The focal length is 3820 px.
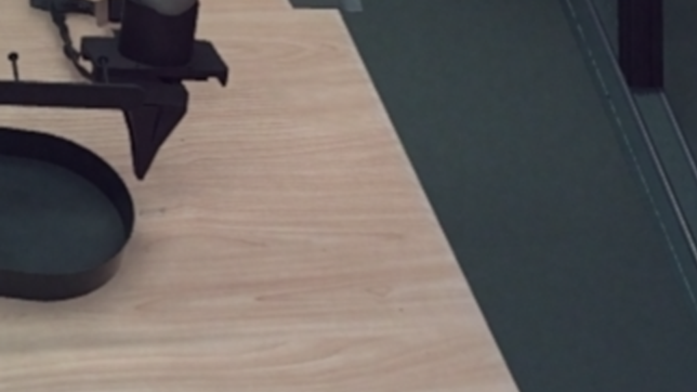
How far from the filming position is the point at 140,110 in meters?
2.83

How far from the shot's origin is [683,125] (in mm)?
4228

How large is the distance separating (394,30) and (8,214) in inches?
53.99

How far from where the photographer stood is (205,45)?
9.458 ft

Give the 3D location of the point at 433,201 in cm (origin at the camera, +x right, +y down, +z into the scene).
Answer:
(9.0, 0.6, 403.0)

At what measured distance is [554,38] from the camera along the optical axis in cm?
428.7

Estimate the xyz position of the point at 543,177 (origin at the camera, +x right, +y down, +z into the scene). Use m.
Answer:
(0.209, -0.020, 4.103)

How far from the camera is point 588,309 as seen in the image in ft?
13.00

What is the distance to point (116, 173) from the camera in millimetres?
2927

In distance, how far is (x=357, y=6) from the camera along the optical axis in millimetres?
3219

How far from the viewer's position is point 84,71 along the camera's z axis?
9.972 ft

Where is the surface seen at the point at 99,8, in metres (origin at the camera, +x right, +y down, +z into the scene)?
(-0.191, -0.144, 2.928)

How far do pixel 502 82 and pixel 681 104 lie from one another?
0.678 ft

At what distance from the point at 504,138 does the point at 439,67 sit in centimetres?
12.1

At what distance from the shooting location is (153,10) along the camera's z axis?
2810 millimetres
